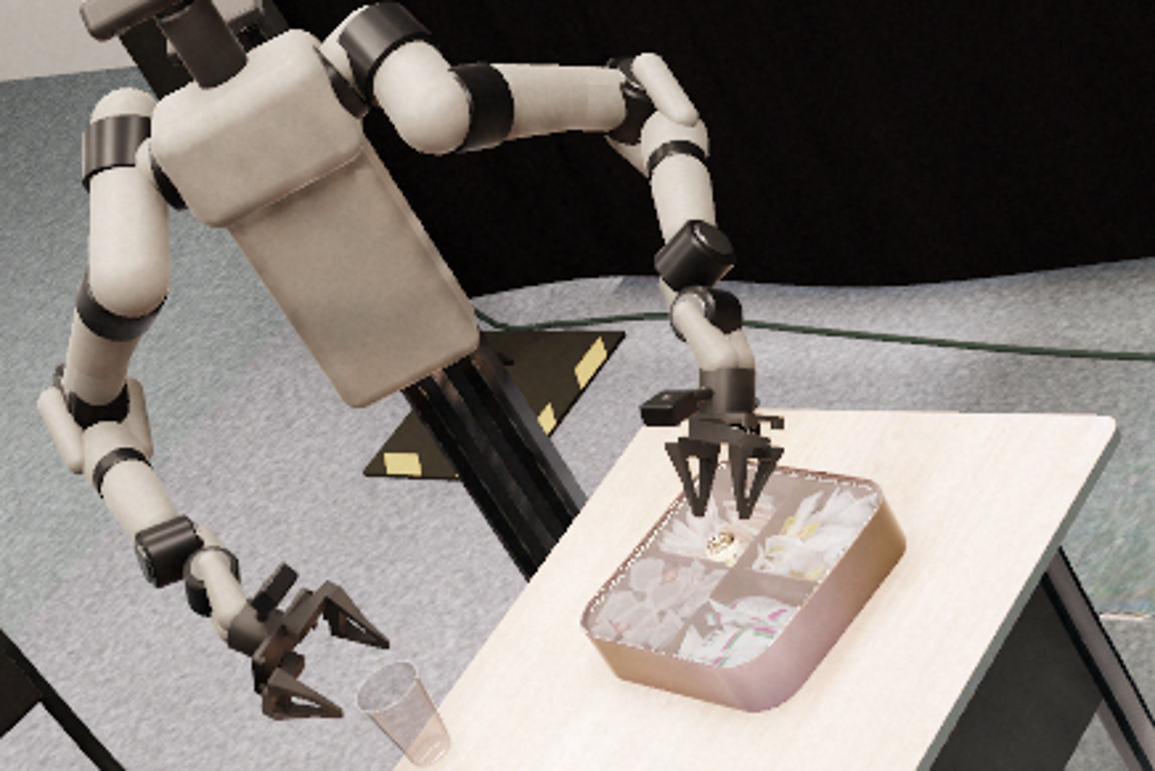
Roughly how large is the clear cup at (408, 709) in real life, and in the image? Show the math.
Actual span: about 10.8 cm
Opposite edges: (372, 673), (448, 749)
Span in the image = sqrt((448 - 372)^2 + (749 - 673)^2) = 107 px
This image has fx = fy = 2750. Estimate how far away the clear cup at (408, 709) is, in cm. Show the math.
Distance from the camera = focal length * actual span / span in the image = 2750 * 10.8 / 107 = 277.6 cm
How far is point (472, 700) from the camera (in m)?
2.805
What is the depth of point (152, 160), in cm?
285.2
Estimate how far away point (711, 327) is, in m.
2.691
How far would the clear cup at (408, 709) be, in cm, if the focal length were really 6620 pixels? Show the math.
Distance from the camera = focal length * actual span / span in the image = 6620 * 10.8 / 107 = 668.2 cm
